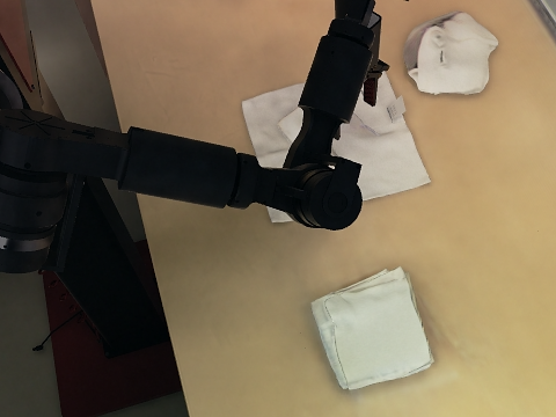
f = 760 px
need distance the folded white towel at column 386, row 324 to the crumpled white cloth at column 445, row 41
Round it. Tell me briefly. Straight line: 0.6 metres.
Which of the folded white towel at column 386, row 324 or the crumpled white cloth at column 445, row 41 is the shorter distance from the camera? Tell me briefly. The folded white towel is nearer the lens.
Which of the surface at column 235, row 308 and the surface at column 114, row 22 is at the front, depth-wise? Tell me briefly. It's the surface at column 235, row 308.
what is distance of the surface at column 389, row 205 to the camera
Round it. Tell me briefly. Its depth is about 1.4 metres.
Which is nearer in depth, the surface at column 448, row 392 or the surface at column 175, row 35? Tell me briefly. Looks like the surface at column 448, row 392.
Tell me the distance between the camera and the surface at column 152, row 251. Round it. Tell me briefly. Approximately 1.4 metres.
